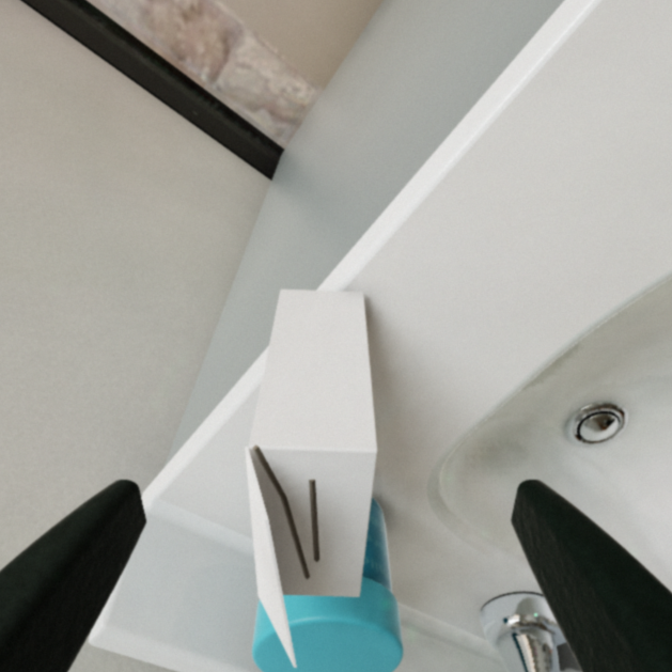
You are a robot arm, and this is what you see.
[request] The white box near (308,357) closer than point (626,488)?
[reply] Yes
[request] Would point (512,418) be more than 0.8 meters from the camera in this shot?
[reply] No
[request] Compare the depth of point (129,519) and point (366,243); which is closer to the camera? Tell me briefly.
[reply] Going with point (129,519).
